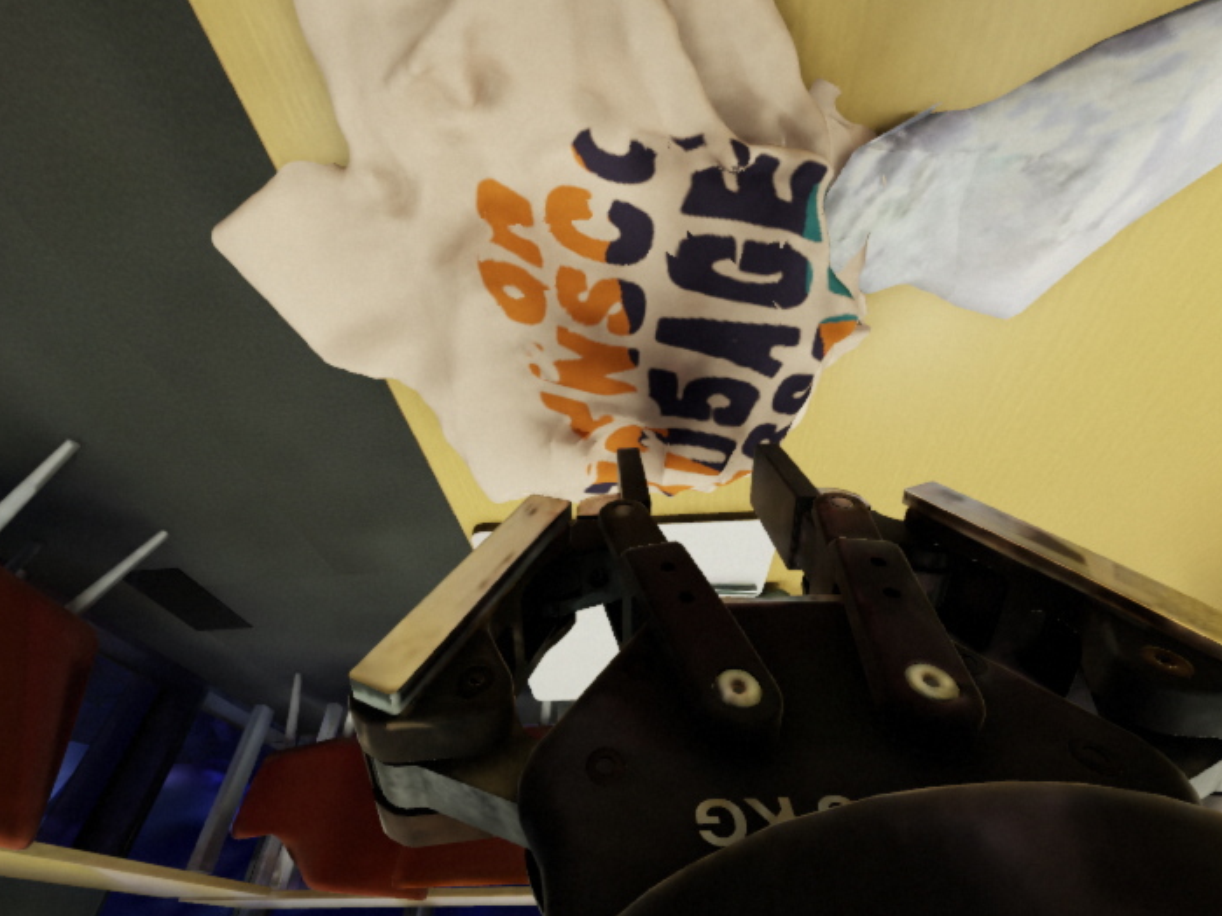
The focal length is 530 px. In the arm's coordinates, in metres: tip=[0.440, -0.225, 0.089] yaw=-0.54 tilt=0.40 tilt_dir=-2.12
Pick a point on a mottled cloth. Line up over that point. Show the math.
Mottled cloth: at (1083, 177)
Where the gripper would land: (693, 461)
Offset right in the image ≈ 0.131 m
Offset up in the image ≈ 0.062 m
Image right, in the arm's axes = (cos(yaw), sin(yaw)) = (cos(-0.54), sin(-0.54)) = (0.858, -0.514)
Image up, in the arm's axes = (-sin(yaw), cos(yaw)) = (0.514, 0.858)
Move = offset right × image right + offset up × image up = 0.131 × (0.858, -0.514) + 0.062 × (0.514, 0.858) = (0.144, -0.014) m
Target = tip + move = (0.440, -0.225) + (0.144, -0.014) = (0.584, -0.239) m
Distance to move = √(0.144² + (-0.014)²) = 0.145 m
Lined up before moving (within 0.02 m)? 0.145 ≥ 0.02, so no
